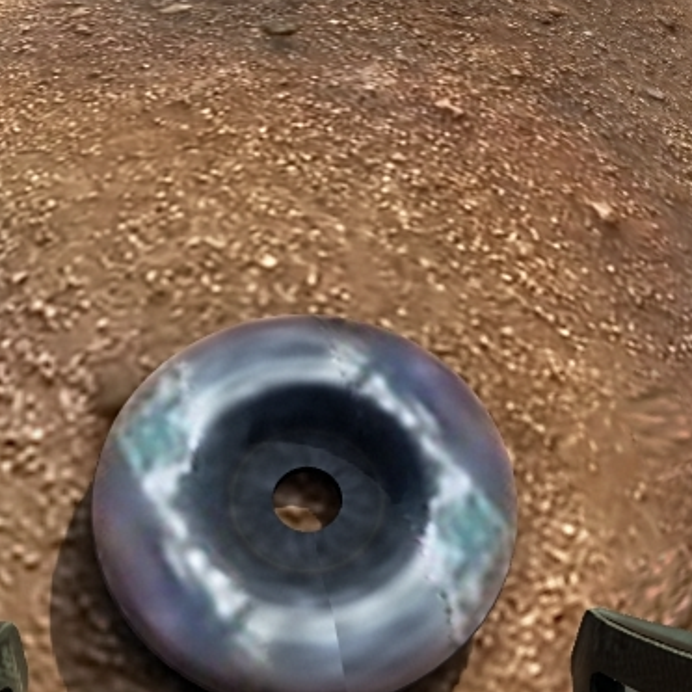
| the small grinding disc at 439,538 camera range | 124 millimetres |
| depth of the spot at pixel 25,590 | 115 millimetres |
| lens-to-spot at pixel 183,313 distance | 161 millimetres |
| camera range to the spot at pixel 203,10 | 257 millimetres |
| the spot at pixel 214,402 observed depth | 136 millimetres |
